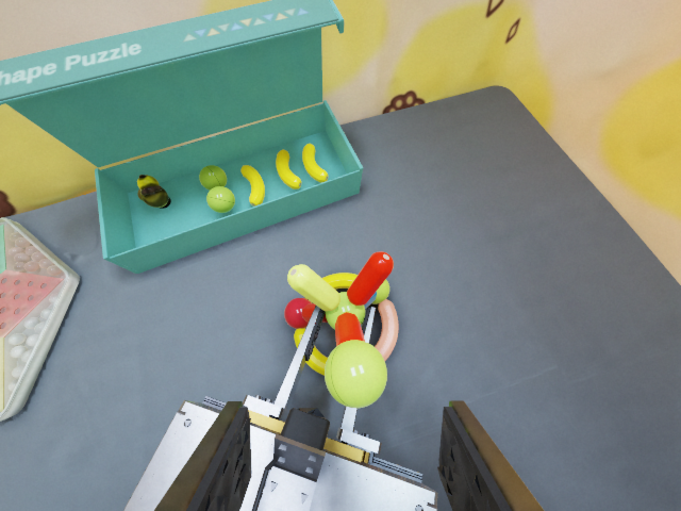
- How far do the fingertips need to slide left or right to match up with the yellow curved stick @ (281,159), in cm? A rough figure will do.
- left: 8 cm
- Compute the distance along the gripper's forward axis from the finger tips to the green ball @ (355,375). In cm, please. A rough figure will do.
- 5 cm
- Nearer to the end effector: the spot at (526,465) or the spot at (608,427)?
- the spot at (526,465)
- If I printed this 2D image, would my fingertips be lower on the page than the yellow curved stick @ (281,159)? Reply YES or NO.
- YES
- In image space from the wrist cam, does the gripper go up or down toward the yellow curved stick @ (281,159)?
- up
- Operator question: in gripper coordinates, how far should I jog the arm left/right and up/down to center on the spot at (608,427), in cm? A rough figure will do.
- right: 27 cm and down: 15 cm
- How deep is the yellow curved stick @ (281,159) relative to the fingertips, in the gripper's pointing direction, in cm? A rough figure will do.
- 33 cm
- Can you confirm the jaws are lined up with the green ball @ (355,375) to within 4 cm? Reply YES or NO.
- YES
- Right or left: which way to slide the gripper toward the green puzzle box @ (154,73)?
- left
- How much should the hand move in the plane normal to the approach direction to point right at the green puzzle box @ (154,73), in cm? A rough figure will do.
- left: 18 cm and up: 20 cm
